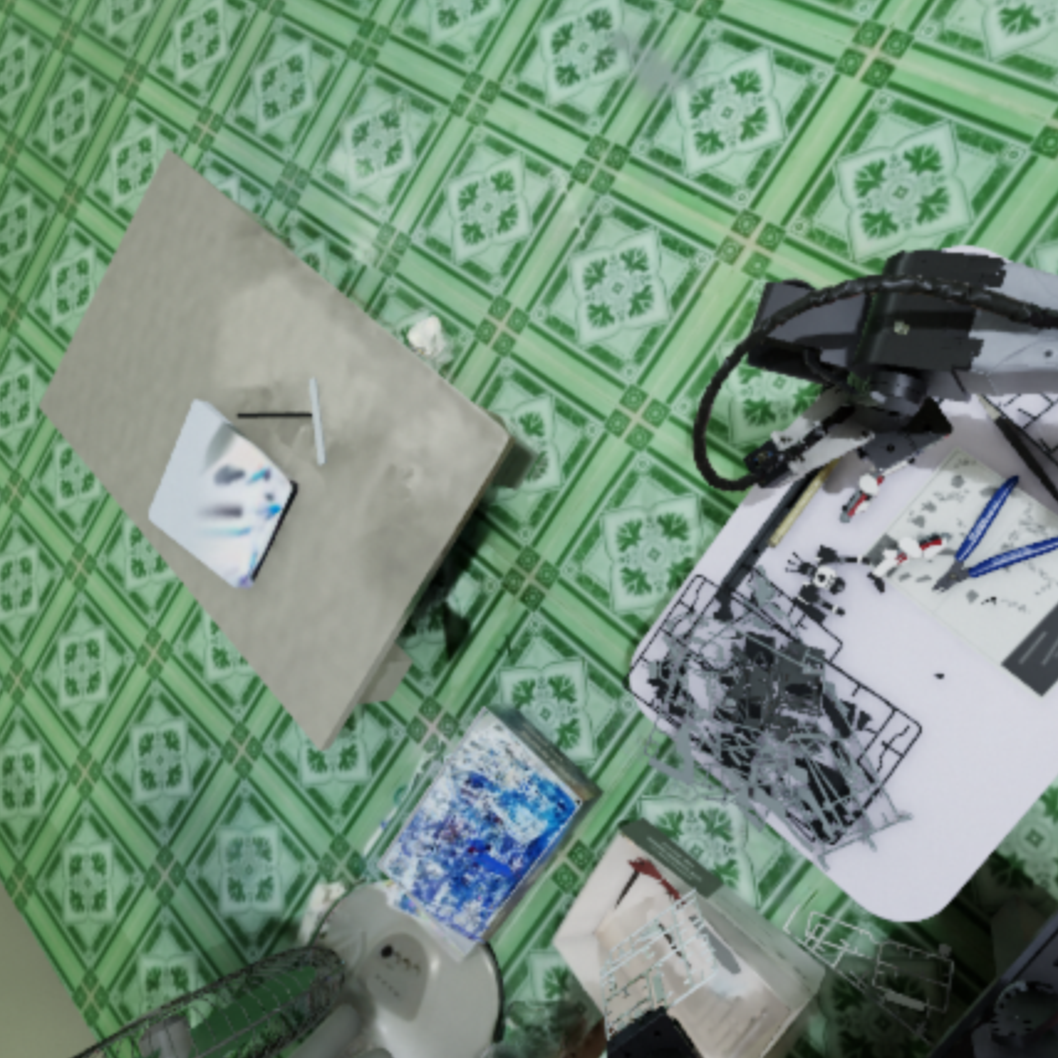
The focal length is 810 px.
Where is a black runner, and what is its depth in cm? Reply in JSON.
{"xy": [813, 615], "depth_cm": 83.4}
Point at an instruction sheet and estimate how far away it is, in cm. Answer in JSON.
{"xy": [1014, 635], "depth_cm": 76.4}
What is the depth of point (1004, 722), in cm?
76.3
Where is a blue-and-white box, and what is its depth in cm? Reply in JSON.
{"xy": [469, 816], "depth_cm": 121.3}
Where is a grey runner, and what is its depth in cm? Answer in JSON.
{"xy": [682, 737], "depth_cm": 84.4}
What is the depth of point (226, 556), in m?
1.223
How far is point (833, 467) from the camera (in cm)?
84.2
